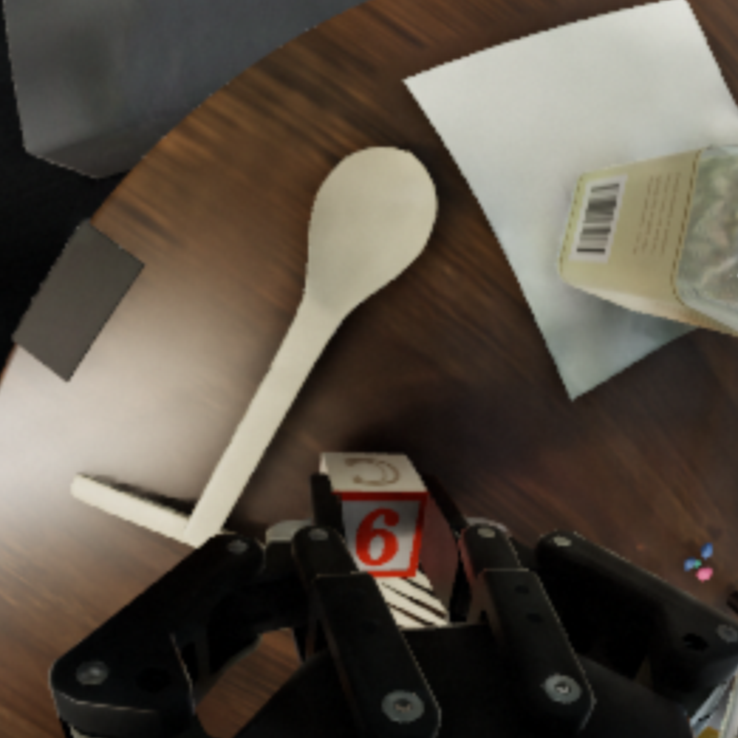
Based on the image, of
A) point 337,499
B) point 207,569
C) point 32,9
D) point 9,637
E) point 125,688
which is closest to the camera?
point 125,688

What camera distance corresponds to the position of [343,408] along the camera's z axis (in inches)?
7.34

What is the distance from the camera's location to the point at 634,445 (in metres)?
0.205

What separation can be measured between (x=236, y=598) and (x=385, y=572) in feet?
0.202

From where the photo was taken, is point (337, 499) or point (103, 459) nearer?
point (337, 499)

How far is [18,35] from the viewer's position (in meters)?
0.693

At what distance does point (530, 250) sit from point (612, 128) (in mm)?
58

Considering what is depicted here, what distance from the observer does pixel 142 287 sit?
16.9cm

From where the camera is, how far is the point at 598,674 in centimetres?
8.3

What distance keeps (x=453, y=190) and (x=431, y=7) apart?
67 mm

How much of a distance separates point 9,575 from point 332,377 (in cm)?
15.8

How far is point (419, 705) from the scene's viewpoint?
67 millimetres

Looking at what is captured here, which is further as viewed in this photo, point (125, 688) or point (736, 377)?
point (736, 377)

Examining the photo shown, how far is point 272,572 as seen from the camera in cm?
11.3

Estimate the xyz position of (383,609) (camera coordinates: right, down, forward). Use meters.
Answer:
(0.003, 0.041, 0.089)

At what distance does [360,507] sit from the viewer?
0.152m

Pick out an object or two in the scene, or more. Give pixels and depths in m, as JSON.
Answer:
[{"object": "napkin", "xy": [555, 100], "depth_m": 0.172}, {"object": "utensil", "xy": [349, 216], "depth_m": 0.172}]

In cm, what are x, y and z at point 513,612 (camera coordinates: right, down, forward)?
(2.7, 4.3, 9.0)
